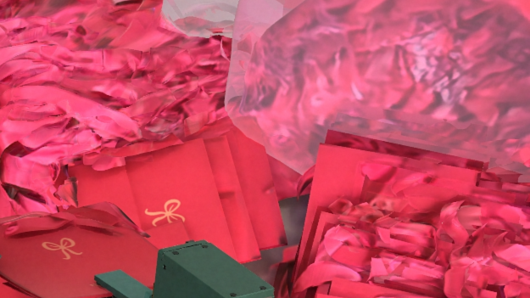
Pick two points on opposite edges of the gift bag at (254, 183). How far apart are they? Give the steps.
Physical size ~ 3.0 cm
Opposite edges: (241, 188), (272, 177)
Apparent size = sqrt((272 - 241)**2 + (188 - 177)**2) = 33 px
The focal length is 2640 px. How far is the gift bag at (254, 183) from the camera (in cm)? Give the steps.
Distance = focal length * physical size / apparent size = 2640 * 3.0 / 33 = 240.0 cm
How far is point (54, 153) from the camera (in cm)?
233.7
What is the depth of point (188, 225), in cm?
231.7
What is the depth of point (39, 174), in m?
2.343
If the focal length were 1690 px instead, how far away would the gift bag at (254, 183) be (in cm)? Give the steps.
Distance = focal length * physical size / apparent size = 1690 * 3.0 / 33 = 153.6 cm
